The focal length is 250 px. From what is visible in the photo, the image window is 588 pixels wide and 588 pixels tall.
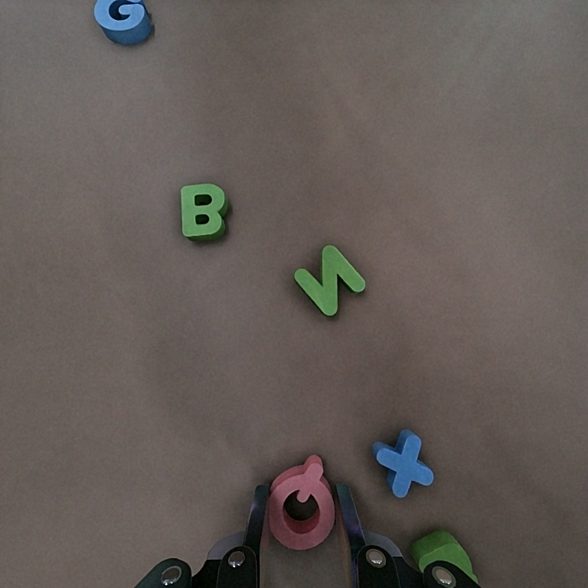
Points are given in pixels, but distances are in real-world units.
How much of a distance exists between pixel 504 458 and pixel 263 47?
0.953 ft

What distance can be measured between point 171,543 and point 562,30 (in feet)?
1.323

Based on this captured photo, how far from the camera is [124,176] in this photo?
0.495 feet

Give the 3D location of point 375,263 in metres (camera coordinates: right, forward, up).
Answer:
(0.049, 0.147, 0.018)

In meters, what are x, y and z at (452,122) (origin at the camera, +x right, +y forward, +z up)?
(0.104, 0.162, 0.113)

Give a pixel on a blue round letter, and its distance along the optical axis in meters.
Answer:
(105, 12), 0.157 meters

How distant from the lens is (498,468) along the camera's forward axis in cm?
13.3

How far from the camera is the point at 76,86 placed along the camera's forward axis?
6.24 inches

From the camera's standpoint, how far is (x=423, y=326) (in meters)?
0.143

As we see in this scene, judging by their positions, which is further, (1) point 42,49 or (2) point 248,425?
(1) point 42,49

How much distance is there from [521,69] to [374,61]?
0.101 m

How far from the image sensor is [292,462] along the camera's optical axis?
131mm

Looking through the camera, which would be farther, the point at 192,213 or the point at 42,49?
the point at 42,49

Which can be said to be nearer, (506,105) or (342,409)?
(342,409)

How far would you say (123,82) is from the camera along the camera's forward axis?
160 millimetres

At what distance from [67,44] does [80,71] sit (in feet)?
0.076

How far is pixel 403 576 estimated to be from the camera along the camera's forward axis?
0.080 meters

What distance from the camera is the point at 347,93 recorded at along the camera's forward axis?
0.534 ft
